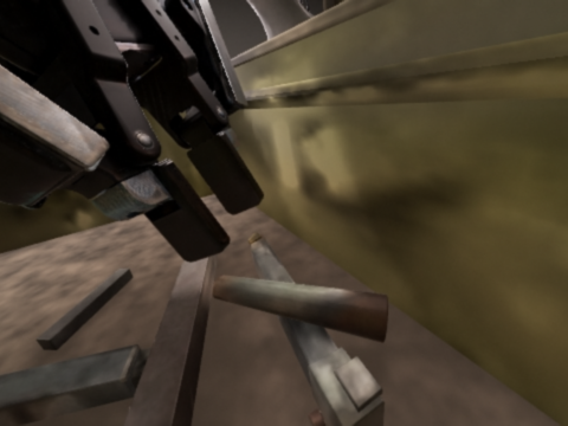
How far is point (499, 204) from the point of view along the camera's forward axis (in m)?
0.090

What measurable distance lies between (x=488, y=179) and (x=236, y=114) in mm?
276

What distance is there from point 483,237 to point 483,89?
58 millimetres

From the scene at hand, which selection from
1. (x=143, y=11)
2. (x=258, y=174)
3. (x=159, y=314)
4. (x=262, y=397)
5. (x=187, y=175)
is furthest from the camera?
(x=187, y=175)

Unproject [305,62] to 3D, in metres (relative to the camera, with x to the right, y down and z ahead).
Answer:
(0.016, -0.100, 0.167)

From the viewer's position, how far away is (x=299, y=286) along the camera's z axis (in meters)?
0.133

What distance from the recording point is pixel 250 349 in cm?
15.6

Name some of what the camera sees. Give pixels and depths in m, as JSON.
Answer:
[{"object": "short tapered rod", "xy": [354, 318], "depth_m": 0.117}, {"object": "small grey bar", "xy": [77, 316], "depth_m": 0.194}]

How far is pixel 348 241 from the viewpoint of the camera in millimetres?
190

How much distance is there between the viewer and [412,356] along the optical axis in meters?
0.132

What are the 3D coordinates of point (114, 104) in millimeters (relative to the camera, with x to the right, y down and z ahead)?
(-47, -30, 77)

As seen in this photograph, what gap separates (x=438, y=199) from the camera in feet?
0.370

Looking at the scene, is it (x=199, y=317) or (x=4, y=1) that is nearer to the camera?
(x=4, y=1)

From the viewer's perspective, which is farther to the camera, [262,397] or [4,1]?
[262,397]

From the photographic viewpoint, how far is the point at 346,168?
0.165 meters

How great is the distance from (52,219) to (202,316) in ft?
0.986

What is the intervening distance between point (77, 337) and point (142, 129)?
183mm

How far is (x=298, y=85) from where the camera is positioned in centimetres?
17.9
